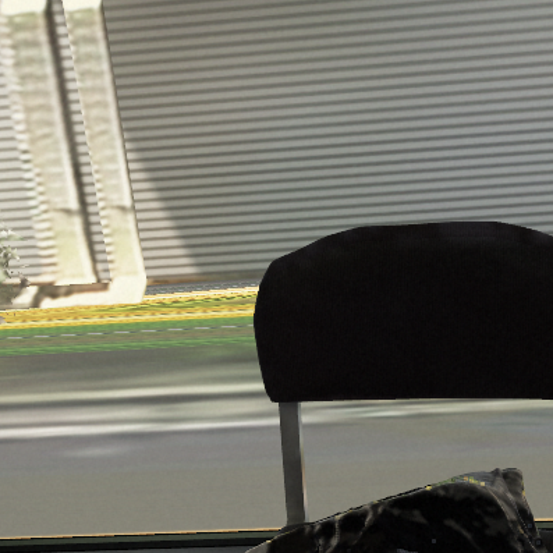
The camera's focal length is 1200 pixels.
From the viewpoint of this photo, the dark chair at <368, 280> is 4.5ft away.
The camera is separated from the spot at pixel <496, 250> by 4.4ft.
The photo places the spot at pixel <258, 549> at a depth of 4.6ft.
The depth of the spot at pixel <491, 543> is 4.4ft.
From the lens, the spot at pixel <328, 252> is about 4.5ft away.
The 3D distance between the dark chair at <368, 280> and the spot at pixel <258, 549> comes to 1.1ft.
